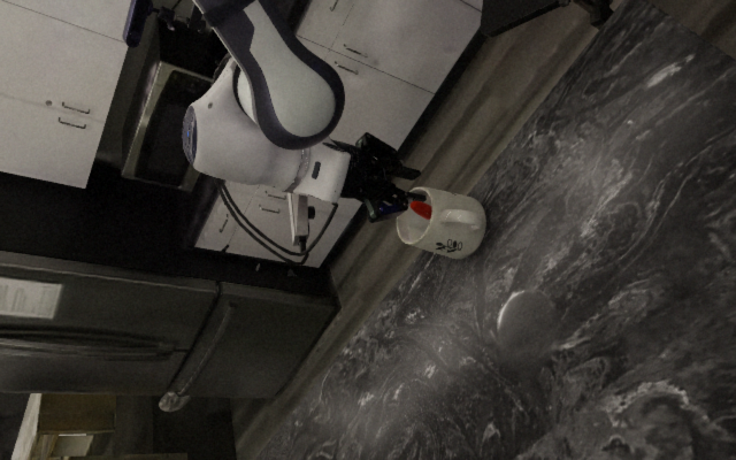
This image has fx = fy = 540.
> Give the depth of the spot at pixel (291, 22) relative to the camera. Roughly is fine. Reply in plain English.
I'd estimate 206 centimeters.
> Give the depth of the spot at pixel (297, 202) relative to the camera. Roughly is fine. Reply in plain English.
I'd estimate 76 centimeters.
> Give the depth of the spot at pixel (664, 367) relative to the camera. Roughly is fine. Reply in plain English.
I'd estimate 57 centimeters.
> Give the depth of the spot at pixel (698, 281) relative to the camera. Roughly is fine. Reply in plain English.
I'd estimate 56 centimeters.
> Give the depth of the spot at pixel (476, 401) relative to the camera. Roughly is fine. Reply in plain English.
I'd estimate 78 centimeters.
